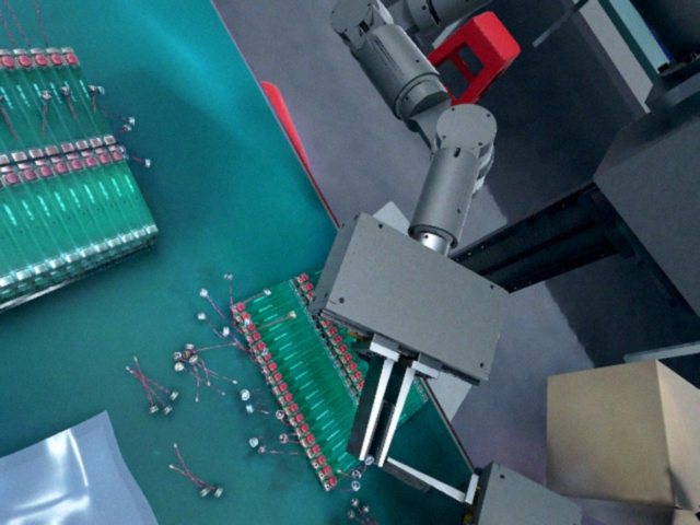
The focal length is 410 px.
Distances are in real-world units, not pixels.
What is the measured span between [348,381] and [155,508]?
0.202 meters

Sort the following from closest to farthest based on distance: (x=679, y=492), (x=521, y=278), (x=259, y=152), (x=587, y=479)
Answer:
1. (x=259, y=152)
2. (x=521, y=278)
3. (x=679, y=492)
4. (x=587, y=479)

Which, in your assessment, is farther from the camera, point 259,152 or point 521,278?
point 521,278

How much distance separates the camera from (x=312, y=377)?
42.3 cm

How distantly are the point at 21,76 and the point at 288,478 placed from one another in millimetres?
398

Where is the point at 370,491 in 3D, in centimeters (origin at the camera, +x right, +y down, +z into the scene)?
(2.0, 23.1, 41.6)

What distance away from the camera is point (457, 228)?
1.178 ft

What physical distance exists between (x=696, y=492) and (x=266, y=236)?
1648mm

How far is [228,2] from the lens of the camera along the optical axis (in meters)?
1.675

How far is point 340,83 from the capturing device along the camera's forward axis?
185.1 centimetres

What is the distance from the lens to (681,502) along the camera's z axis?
1.252 m

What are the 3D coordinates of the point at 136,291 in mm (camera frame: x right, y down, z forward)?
(-193, 26, 373)

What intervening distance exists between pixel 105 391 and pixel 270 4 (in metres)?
1.923

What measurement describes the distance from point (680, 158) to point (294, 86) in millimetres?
1520

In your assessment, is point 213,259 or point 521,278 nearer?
point 213,259

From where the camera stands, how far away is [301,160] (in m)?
0.537

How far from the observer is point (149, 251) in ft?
1.284

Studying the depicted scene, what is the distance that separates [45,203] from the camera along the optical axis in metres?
0.318

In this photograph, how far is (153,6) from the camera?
50.0cm

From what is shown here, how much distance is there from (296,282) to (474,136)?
0.236 meters

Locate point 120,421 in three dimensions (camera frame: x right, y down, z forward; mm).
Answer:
(-184, 128, 331)

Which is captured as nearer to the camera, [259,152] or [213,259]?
[213,259]

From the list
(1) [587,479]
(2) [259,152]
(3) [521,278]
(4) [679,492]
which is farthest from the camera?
(1) [587,479]
